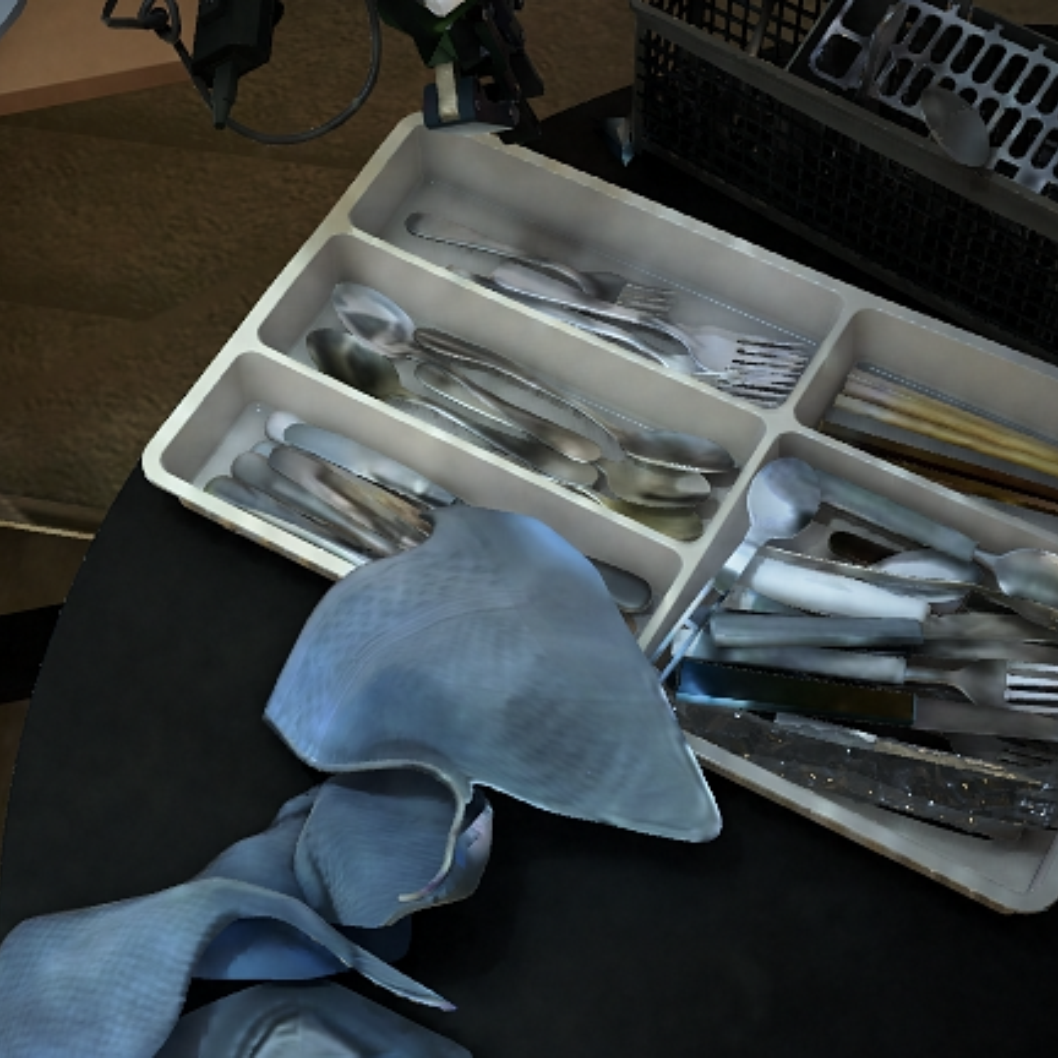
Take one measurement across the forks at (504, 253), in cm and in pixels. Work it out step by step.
True span ≈ 15.4 cm
Edge pixels: (404, 222), (656, 301)
Span in the image = √((656 - 404)² + (301 - 222)²) = 264 px
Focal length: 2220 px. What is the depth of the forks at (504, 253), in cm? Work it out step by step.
Depth = focal length × true span / span in the image = 2220 × 15.4 / 264 = 129.5 cm
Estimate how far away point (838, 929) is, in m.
1.043
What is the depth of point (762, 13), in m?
1.208
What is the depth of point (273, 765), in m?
1.109
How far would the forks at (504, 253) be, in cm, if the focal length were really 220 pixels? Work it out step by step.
Depth = focal length × true span / span in the image = 220 × 15.4 / 264 = 12.8 cm
